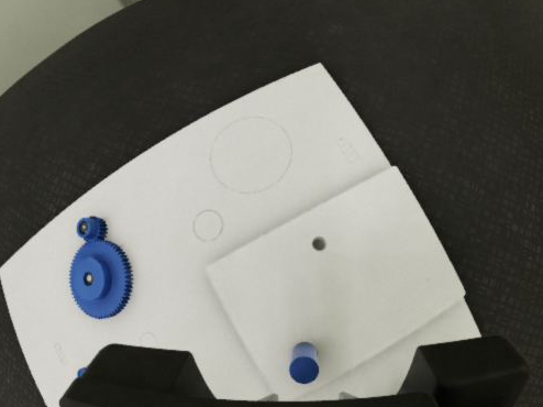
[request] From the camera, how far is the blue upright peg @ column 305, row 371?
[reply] 15.6 cm
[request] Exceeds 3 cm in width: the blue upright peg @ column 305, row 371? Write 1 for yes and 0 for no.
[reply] 0
